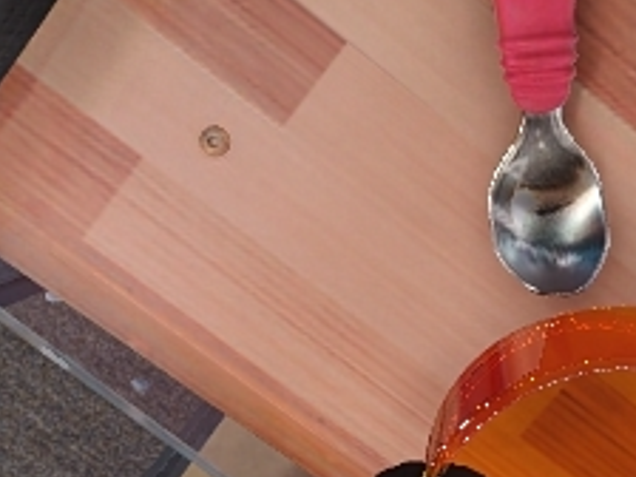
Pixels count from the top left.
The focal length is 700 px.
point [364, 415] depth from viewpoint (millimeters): 209
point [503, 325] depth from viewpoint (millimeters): 194
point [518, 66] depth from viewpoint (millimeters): 159
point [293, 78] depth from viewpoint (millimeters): 191
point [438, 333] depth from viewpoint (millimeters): 199
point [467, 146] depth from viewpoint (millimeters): 184
